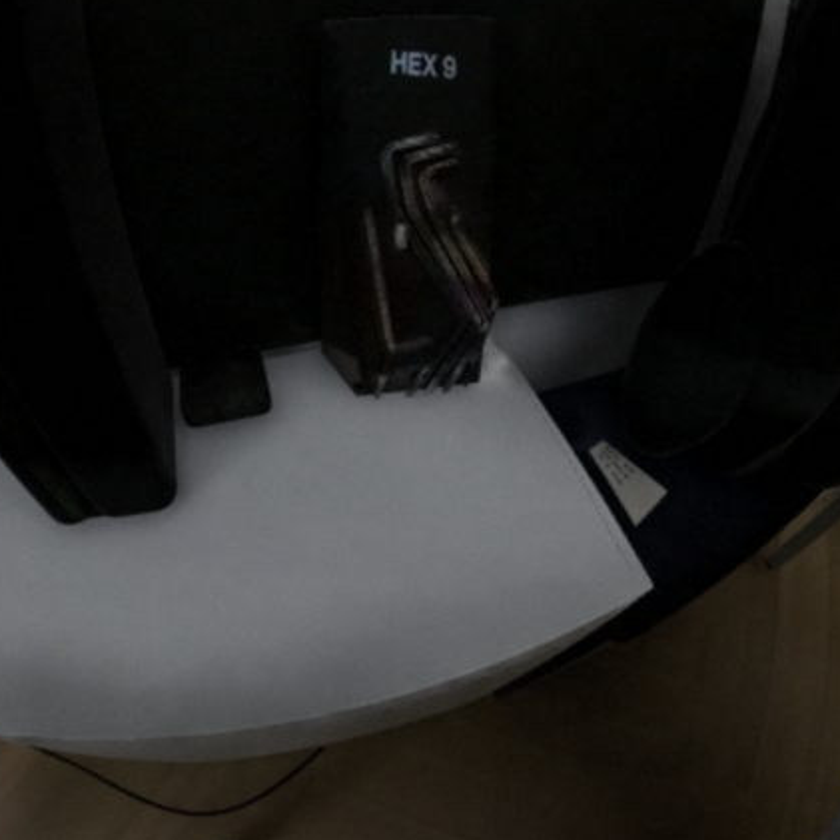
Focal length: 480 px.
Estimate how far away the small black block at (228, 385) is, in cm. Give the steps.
Actual size ≈ 6.3 cm
Edge pixels: (179, 395), (267, 378)
Size in the image = √((267 - 179)² + (395 - 378)²) = 90 px
Depth = focal length × actual size / size in the image = 480 × 6.3 / 90 = 33.6 cm
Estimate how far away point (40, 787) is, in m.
0.434
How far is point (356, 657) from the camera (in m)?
0.214
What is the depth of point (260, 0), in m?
0.207
